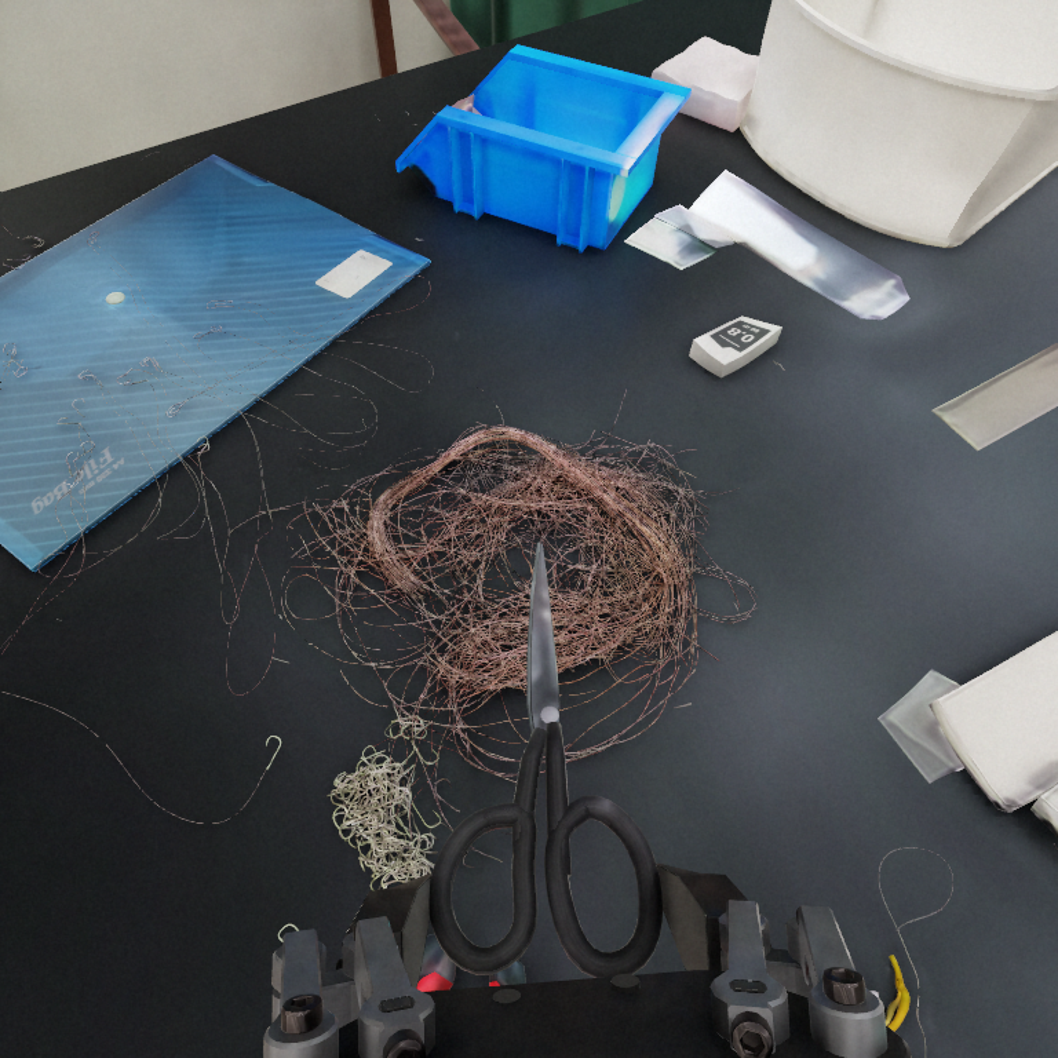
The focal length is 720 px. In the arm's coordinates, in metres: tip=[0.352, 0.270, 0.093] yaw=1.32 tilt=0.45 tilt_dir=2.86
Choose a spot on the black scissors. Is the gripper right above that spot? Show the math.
Black scissors: at (544, 734)
Spot straight below the gripper: (534, 917)
Offset right in the picture ≈ 0.002 m
Offset up in the picture ≈ 0.040 m
Picture right, in the arm's axes = (cos(yaw), sin(yaw)) = (cos(1.32), sin(1.32)) = (0.248, 0.969)
Picture up, in the arm's axes = (-sin(yaw), cos(yaw)) = (-0.969, 0.248)
Move = offset right * picture right + offset up * picture up = 0.002 * (0.248, 0.969) + 0.040 * (-0.969, 0.248) = (-0.038, 0.012) m
New position = tip + move = (0.352, 0.270) + (-0.038, 0.012) = (0.314, 0.282) m
Length of the move = sqrt((-0.038)^2 + 0.012^2) = 0.040 m
Lined up (within 0.02 m)? 0.040 >= 0.02, so no
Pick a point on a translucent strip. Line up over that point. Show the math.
Translucent strip: at (1014, 409)
Spot straight below the gripper: (534, 917)
Offset right in the picture ≈ 0.325 m
Offset up in the picture ≈ 0.275 m
Picture right, in the arm's axes = (cos(yaw), sin(yaw)) = (cos(1.32), sin(1.32)) = (0.248, 0.969)
Picture up, in the arm's axes = (-sin(yaw), cos(yaw)) = (-0.969, 0.248)
Move = offset right * picture right + offset up * picture up = 0.325 * (0.248, 0.969) + 0.275 * (-0.969, 0.248) = (-0.186, 0.383) m
New position = tip + move = (0.352, 0.270) + (-0.186, 0.383) = (0.166, 0.653) m
Length of the move = sqrt((-0.186)^2 + 0.383^2) = 0.426 m
Lined up to begin with (within 0.02 m)? 0.426 >= 0.02, so no
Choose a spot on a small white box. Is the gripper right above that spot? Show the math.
Small white box: at (729, 354)
Spot straight below the gripper: (534, 917)
Offset right in the picture ≈ 0.143 m
Offset up in the picture ≈ 0.317 m
Picture right, in the arm's axes = (cos(yaw), sin(yaw)) = (cos(1.32), sin(1.32)) = (0.248, 0.969)
Picture up, in the arm's axes = (-sin(yaw), cos(yaw)) = (-0.969, 0.248)
Move = offset right * picture right + offset up * picture up = 0.143 * (0.248, 0.969) + 0.317 * (-0.969, 0.248) = (-0.272, 0.217) m
New position = tip + move = (0.352, 0.270) + (-0.272, 0.217) = (0.080, 0.487) m
Length of the move = sqrt((-0.272)^2 + 0.217^2) = 0.348 m
Lined up (within 0.02 m)? 0.348 >= 0.02, so no
